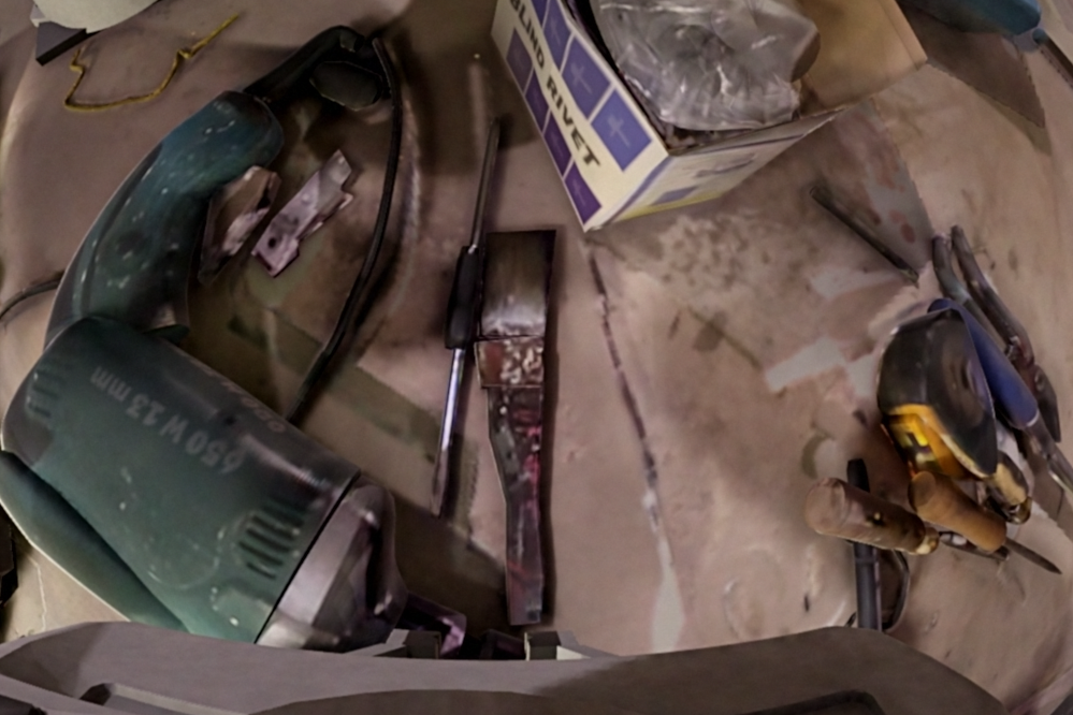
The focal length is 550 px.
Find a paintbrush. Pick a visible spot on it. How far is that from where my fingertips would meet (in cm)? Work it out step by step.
Where the fingertips would meet: at (483, 652), depth ≈ 16.0 cm
Paintbrush: at (528, 273), depth ≈ 28.4 cm
Ahead = object depth - fingertip depth = 28.4 - 16.0 = 12.4 cm
Right of the fingertips ≈ 2.2 cm
Down from the fingertips ≈ -14.3 cm
Distance = √(ahead² + right² + down²) = √(12.4² + 2.2² + (-14.3)²) = 19.1 cm
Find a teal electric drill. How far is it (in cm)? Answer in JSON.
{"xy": [222, 527], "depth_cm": 18.1}
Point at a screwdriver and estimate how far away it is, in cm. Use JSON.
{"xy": [465, 279], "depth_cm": 27.6}
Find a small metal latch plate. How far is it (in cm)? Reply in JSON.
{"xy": [325, 188], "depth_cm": 28.2}
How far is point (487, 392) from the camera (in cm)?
27.6
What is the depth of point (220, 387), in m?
0.212
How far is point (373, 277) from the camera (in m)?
0.283
